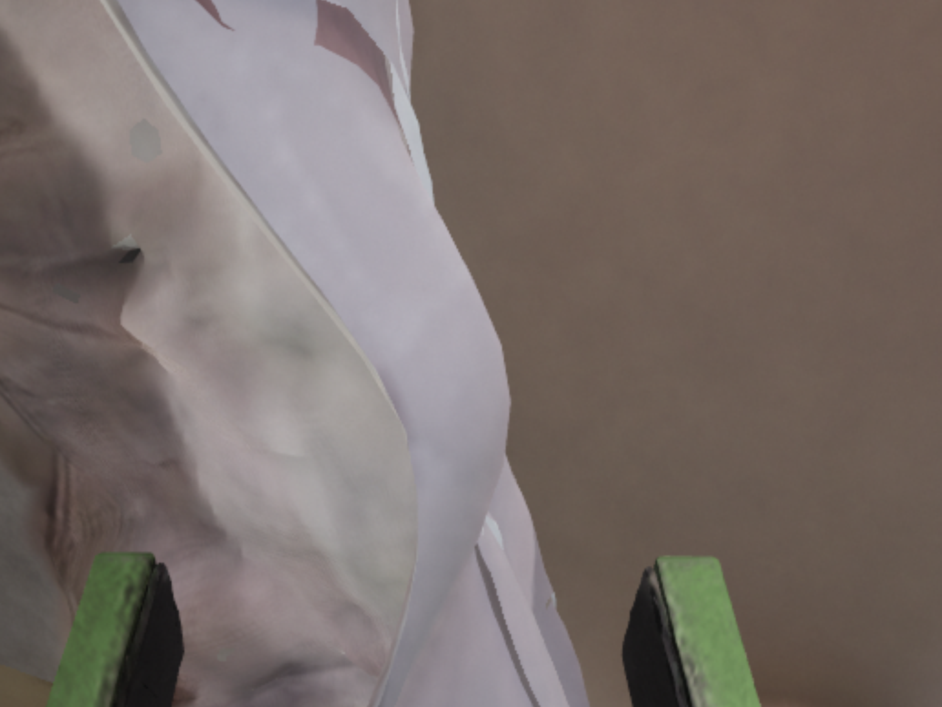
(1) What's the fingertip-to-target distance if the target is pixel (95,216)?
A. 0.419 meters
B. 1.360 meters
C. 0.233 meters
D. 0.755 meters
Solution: A
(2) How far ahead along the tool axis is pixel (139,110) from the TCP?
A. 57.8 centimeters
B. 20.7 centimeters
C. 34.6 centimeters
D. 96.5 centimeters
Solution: C
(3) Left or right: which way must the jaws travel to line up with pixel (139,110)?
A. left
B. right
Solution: A
